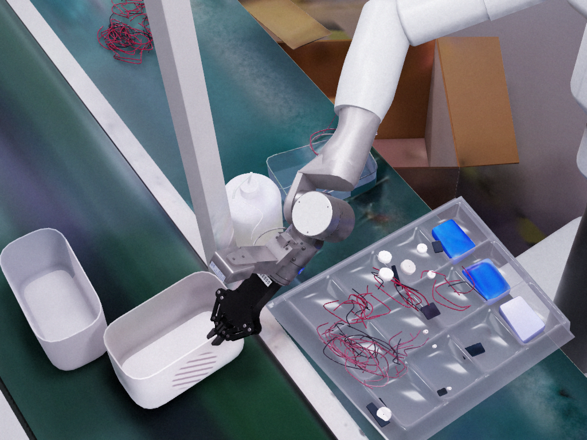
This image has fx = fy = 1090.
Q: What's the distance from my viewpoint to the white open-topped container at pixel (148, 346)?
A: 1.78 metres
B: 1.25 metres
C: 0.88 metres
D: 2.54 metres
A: A
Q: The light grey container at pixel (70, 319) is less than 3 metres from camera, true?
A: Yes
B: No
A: A
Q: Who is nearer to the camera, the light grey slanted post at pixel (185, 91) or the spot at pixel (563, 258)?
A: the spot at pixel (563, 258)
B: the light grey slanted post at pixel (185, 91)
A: B
